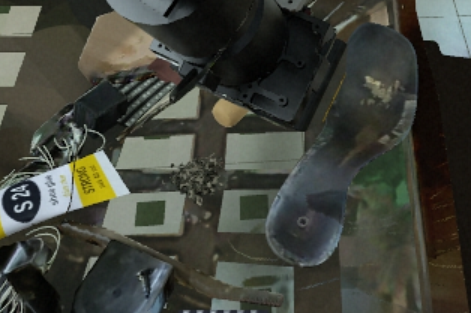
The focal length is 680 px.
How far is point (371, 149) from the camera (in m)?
0.529
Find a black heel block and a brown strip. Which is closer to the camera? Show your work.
Black heel block: at (86, 110), depth ≈ 52.7 cm
Brown strip: at (275, 298), depth ≈ 45.7 cm
Compare the depths: 45.7 < 52.7
Closer: brown strip
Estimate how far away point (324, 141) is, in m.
0.530
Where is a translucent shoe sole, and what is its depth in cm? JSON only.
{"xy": [387, 89], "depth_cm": 57.2}
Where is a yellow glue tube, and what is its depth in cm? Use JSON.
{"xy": [47, 202], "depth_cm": 48.1}
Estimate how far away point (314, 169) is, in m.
0.508
